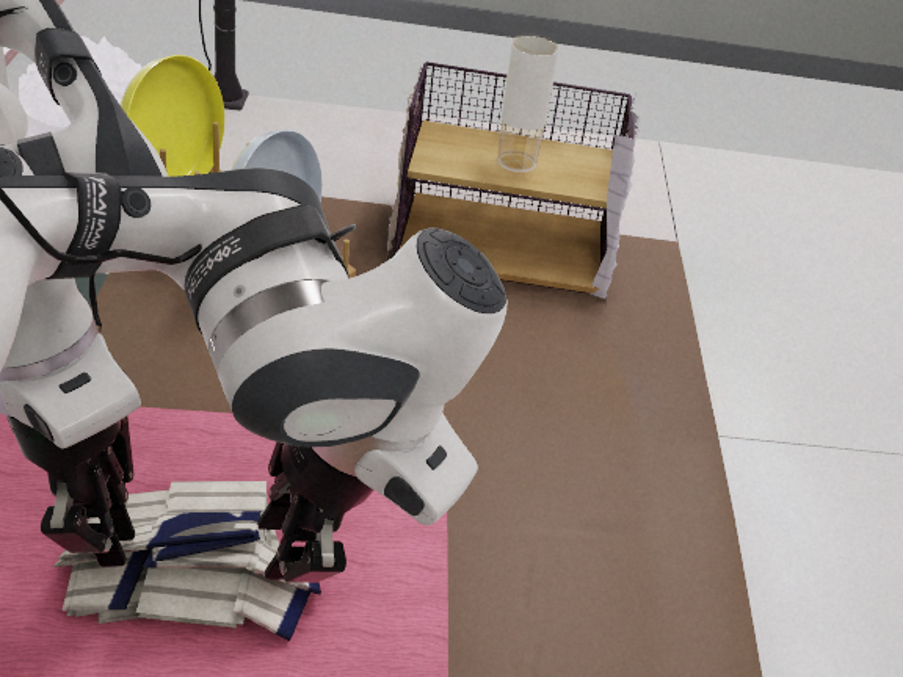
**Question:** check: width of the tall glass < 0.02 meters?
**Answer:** nope

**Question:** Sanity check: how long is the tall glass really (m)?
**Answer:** approx. 0.19 meters

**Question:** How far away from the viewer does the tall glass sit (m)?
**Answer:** approx. 1.54 meters

